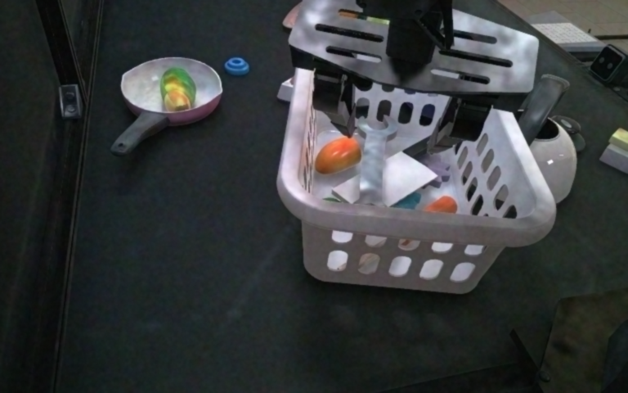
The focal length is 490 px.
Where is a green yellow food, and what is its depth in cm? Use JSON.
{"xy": [171, 88], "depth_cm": 56.4}
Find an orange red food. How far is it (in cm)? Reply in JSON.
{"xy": [343, 159], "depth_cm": 50.3}
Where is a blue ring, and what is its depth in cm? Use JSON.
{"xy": [239, 65], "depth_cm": 66.4}
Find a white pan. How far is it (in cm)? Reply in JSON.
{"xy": [147, 97], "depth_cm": 60.6}
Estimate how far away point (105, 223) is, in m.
0.448
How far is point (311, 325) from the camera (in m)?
0.387
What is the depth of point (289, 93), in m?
0.615
